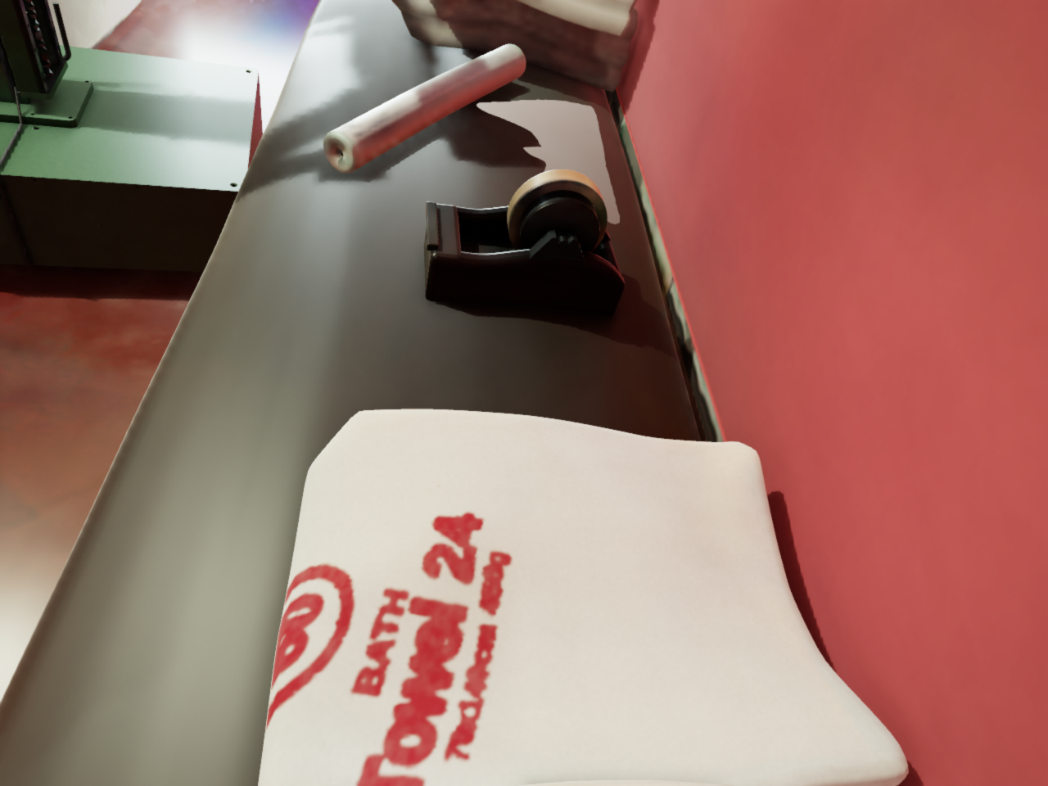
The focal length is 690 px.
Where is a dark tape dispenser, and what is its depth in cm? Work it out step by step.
Position in the image: (473, 257)
Opposite edges: (424, 250), (618, 266)
Size in the image = √((618 − 424)² + (266 − 250)²) = 195 px
True size ≈ 18.5 cm
Depth = focal length × true size / size in the image = 690 × 18.5 / 195 = 65.5 cm
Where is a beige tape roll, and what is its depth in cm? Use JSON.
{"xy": [580, 183], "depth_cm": 61.7}
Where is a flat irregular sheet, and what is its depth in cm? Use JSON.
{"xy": [577, 133], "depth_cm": 94.9}
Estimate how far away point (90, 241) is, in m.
1.274
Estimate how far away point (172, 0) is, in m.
2.287
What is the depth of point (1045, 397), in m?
0.315
